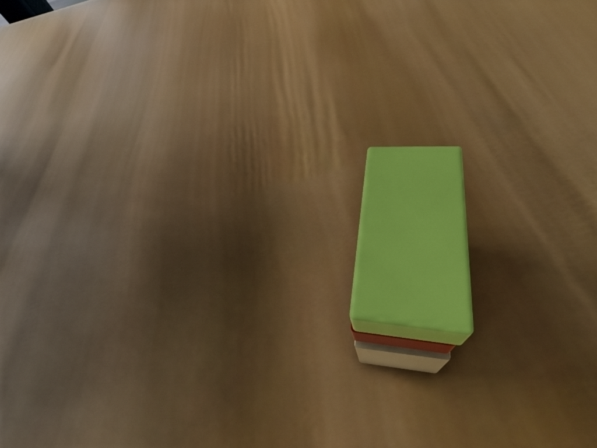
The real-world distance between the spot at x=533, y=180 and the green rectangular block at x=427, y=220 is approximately 103 mm.
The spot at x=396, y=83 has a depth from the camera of 219 mm.
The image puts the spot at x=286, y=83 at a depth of 242 mm.
